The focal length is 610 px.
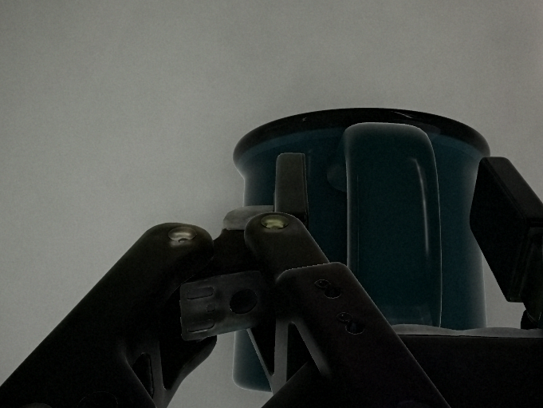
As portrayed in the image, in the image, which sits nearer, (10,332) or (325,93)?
(10,332)

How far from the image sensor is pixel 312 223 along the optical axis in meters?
0.20

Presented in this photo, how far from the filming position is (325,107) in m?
0.32

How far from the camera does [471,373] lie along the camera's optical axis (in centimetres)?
8.9

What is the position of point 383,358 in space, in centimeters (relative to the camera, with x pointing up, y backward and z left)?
(-2.0, -8.1, -1.5)

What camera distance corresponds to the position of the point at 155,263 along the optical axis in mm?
109

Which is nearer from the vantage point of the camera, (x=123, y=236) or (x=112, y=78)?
(x=123, y=236)

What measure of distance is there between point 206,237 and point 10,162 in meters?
0.23

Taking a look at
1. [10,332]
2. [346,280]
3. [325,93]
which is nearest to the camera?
[346,280]

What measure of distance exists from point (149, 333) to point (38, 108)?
25.3cm

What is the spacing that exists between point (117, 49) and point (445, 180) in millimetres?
201

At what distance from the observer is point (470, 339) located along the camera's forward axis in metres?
0.10

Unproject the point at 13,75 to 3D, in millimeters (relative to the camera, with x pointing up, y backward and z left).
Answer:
(69, -327, 138)

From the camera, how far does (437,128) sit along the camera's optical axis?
208 millimetres

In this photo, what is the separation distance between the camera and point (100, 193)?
0.31m

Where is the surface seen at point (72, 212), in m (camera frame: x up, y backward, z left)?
(-0.004, -0.303, 0.099)

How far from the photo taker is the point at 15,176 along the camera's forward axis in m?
0.31

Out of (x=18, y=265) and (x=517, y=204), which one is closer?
(x=517, y=204)

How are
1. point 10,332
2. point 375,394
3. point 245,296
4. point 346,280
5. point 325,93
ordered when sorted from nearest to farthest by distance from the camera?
1. point 375,394
2. point 346,280
3. point 245,296
4. point 10,332
5. point 325,93

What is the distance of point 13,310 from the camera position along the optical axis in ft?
0.95

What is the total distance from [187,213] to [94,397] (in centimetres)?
22.4

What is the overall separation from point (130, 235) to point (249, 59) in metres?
0.11

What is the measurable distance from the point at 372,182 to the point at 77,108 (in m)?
0.21
